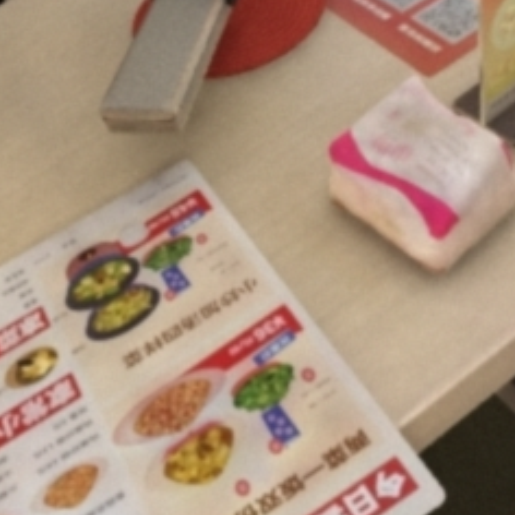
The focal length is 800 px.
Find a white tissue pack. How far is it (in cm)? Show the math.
Location: (430, 204)
Edges: (353, 123), (492, 228)
Apparent span = √((492 − 353)² + (228 − 123)²) = 174 px
True span ≈ 10.6 cm
Distance = focal length × true span ÷ apparent span = 800 × 10.6 ÷ 174 = 48.7 cm
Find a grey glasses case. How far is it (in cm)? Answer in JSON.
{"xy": [188, 20], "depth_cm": 60.0}
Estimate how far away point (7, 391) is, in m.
0.502
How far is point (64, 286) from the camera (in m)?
0.548
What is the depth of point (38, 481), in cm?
45.7
